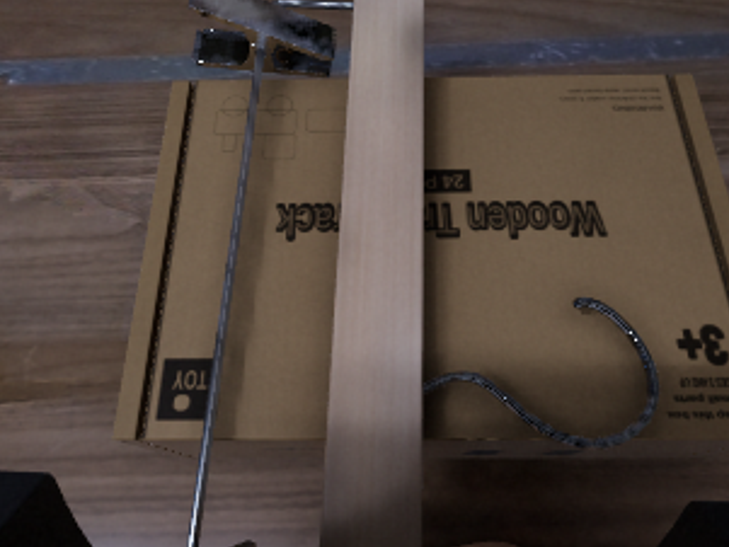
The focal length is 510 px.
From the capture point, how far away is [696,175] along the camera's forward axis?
7.68 inches

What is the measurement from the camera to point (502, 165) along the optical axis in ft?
0.648

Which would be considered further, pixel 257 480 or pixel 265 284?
pixel 257 480

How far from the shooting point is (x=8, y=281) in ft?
0.811

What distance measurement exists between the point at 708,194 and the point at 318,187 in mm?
142

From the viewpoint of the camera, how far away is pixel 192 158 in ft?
0.657

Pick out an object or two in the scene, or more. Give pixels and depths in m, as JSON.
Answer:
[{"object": "long wooden beam", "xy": [386, 54], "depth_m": 0.198}]

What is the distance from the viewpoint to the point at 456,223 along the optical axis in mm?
187

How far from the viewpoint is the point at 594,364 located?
6.44 inches

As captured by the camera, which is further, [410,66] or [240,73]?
[240,73]

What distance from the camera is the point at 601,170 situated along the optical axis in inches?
7.73

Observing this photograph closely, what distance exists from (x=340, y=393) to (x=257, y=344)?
0.120ft

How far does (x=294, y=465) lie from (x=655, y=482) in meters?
0.149

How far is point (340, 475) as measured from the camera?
137 millimetres

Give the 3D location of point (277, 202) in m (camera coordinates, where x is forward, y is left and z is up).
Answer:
(0.191, 0.032, 0.024)

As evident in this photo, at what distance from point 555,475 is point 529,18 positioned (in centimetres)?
26.0

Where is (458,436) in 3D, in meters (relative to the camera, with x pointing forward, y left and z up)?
(0.154, -0.029, -0.052)
